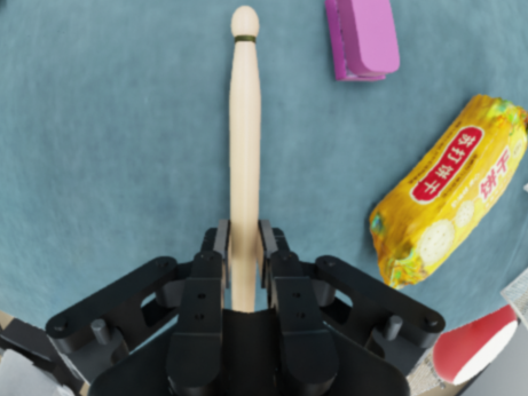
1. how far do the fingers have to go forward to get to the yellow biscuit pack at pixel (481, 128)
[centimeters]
Approx. 0.7 cm.
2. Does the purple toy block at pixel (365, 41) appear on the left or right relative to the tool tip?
Right.
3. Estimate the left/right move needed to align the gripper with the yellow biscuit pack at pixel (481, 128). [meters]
Right 0.180 m.
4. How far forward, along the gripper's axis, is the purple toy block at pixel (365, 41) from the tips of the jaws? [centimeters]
Approx. 0.7 cm.
